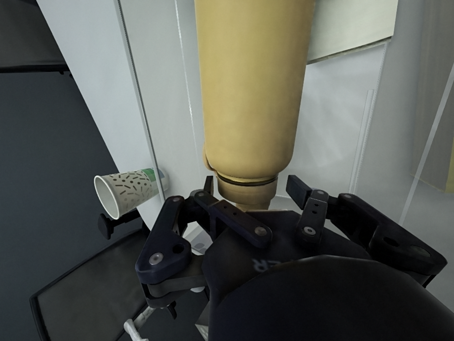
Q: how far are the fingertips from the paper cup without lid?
My estimate: 8.9 inches.

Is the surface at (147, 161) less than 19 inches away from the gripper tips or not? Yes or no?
yes

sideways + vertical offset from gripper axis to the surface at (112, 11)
Move the gripper 9.5 inches to the left and 10.1 inches up.

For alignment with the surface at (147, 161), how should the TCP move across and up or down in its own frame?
To line the gripper up with the surface at (147, 161) in its own frame, it should move 9.0 inches to the left and 1.6 inches down.

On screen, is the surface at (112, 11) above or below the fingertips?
In the picture, the surface at (112, 11) is above the fingertips.

